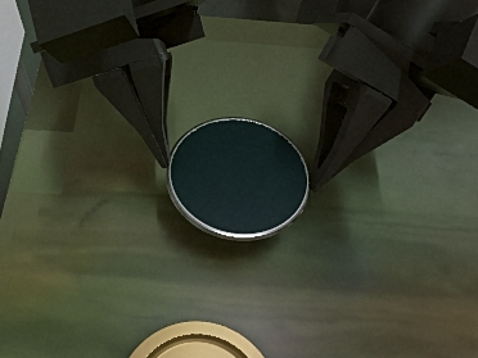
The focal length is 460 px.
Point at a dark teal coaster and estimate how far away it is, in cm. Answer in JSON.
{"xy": [252, 196], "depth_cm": 32.7}
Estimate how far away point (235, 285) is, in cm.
35.1
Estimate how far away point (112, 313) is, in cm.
33.6
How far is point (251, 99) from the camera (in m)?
0.432
